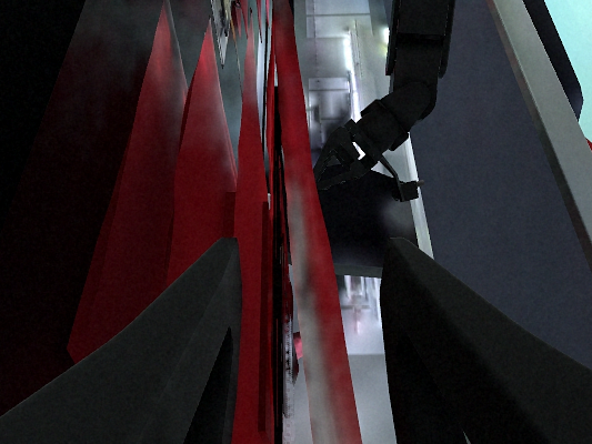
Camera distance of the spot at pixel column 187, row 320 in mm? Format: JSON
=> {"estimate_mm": 49}
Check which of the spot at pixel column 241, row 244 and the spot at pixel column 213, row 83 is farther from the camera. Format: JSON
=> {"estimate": "spot at pixel column 213, row 83"}
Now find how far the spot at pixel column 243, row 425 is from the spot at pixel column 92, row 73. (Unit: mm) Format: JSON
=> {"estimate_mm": 143}
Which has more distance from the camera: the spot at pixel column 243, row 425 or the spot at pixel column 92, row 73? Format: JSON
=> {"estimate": "spot at pixel column 92, row 73"}
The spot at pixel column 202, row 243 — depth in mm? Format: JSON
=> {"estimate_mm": 192}
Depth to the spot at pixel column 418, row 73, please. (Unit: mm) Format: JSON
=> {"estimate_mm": 618}
